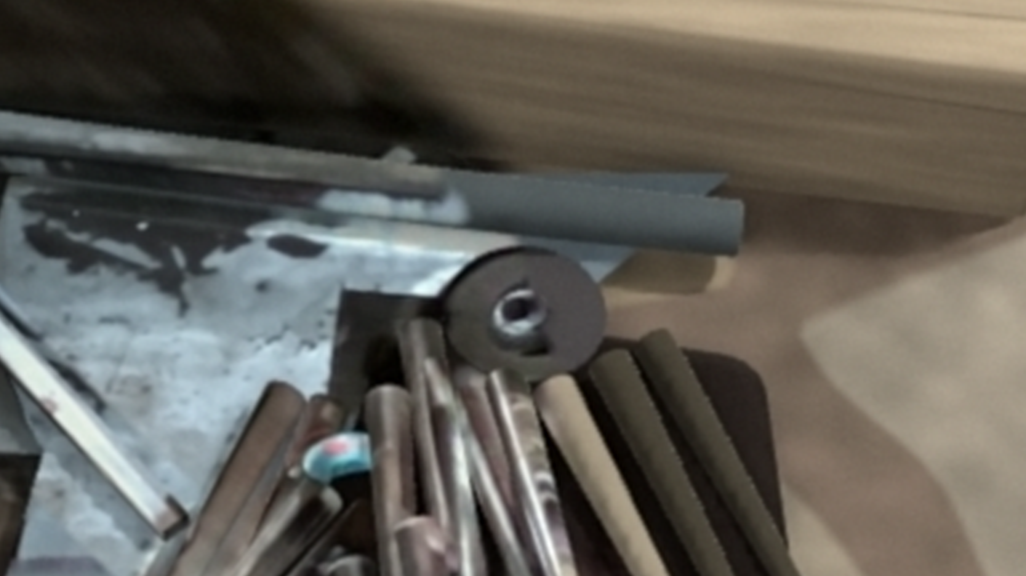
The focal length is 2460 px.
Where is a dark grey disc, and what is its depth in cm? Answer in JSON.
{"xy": [518, 326], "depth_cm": 134.1}
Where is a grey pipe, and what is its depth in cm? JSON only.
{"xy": [592, 217], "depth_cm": 136.0}
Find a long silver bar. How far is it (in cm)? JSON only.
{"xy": [46, 390], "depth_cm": 127.6}
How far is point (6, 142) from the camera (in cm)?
133.6
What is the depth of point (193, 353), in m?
1.314
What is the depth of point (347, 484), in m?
1.282
